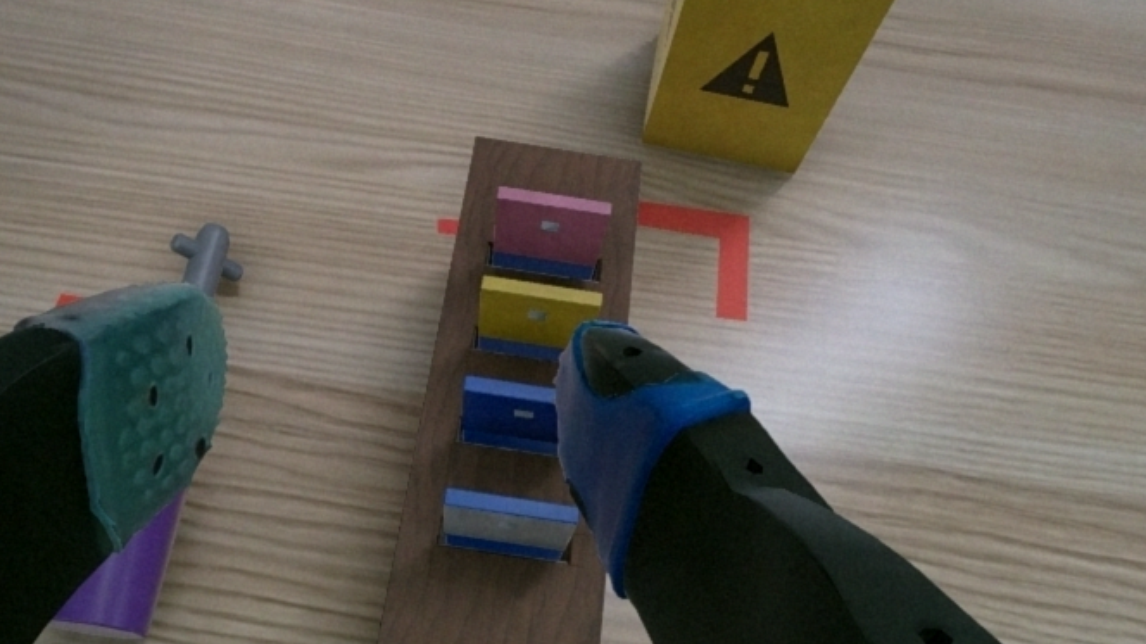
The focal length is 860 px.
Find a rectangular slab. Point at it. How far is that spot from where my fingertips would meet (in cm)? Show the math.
Where the fingertips would meet: at (402, 308), depth ≈ 12.1 cm
Rectangular slab: at (549, 225), depth ≈ 20.3 cm
Forward = object depth - fingertip depth = 20.3 - 12.1 = 8.2 cm
Right of the fingertips ≈ 2.3 cm
Down from the fingertips ≈ -2.6 cm
Total distance = √(forward² + right² + down²) = √(8.2² + 2.3² + (-2.6)²) = 8.9 cm
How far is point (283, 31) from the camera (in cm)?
31.5
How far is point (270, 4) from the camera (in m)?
0.320
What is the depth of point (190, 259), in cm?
25.4
